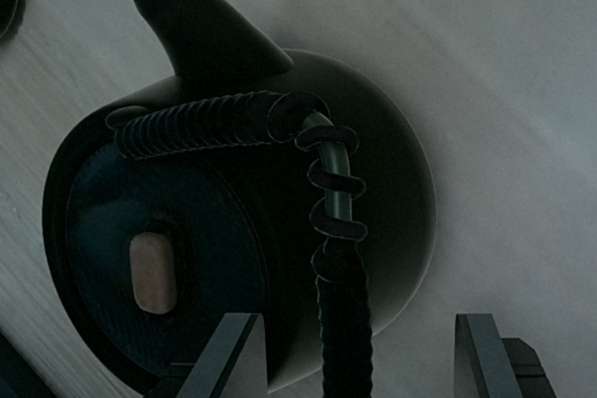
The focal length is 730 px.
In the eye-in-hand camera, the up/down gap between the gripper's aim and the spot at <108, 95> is 1.5 inches up.
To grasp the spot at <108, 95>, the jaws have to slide left.
